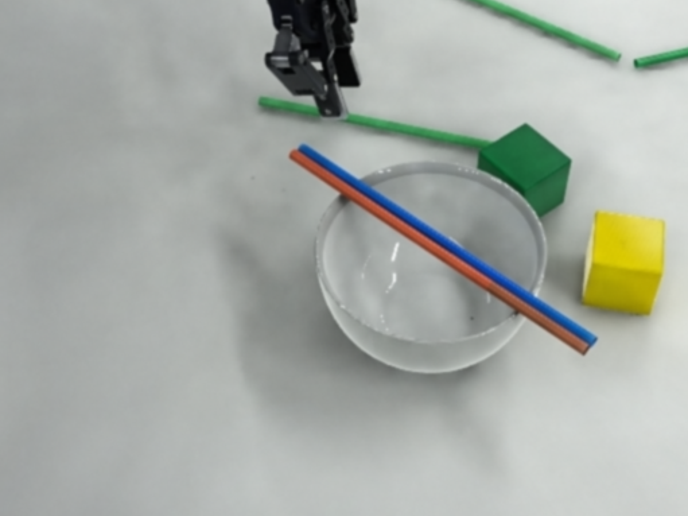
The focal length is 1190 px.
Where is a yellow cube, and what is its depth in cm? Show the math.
Position in the image: (626, 252)
Endpoints: (617, 311), (631, 215)
Size in the image = sqrt((631 - 617)^2 + (311 - 215)^2) = 97 px
True size ≈ 6.9 cm
Distance = focal length * true size / size in the image = 1190 * 6.9 / 97 = 84.6 cm
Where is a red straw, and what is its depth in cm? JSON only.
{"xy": [392, 218], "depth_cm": 78.0}
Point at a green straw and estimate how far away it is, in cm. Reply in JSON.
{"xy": [416, 130], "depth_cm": 94.9}
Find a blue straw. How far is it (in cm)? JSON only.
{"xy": [313, 155], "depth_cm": 81.4}
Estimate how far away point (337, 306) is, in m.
0.747
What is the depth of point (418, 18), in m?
1.049
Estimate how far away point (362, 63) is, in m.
1.008
